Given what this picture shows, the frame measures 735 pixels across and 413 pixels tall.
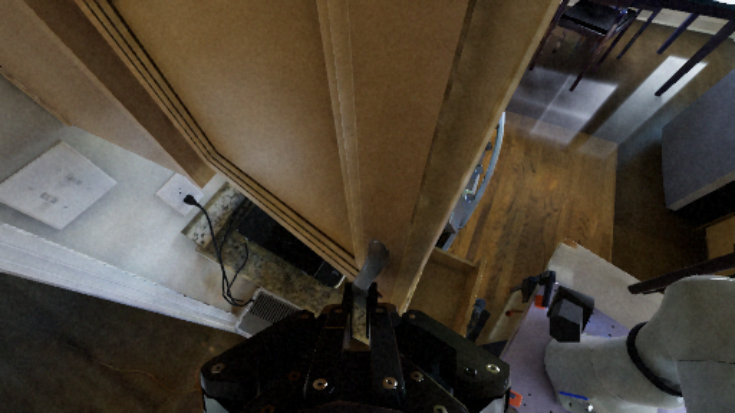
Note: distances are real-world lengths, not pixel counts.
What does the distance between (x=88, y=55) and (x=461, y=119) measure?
1.096 feet

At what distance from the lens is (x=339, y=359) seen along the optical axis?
0.12 metres

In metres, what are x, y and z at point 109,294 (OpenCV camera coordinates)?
(-0.608, 0.208, 0.661)

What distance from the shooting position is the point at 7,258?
0.47 meters

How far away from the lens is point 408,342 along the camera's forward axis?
0.15 m

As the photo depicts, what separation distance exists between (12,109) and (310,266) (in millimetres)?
604

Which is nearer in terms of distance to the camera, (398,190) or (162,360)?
(398,190)

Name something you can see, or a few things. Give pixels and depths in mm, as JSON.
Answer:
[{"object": "oven door handle", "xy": [500, 134], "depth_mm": 1199}]

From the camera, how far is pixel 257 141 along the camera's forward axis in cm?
20.6

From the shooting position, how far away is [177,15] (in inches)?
5.66

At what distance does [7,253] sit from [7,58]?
330 millimetres

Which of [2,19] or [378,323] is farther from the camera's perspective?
[2,19]

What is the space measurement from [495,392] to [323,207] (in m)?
0.15

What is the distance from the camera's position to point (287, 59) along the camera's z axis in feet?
0.36

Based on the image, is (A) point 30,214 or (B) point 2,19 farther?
(A) point 30,214

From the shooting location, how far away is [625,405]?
526mm

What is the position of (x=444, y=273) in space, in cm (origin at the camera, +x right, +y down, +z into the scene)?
(27.3, 23.7, 99.6)

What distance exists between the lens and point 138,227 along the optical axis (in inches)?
26.59
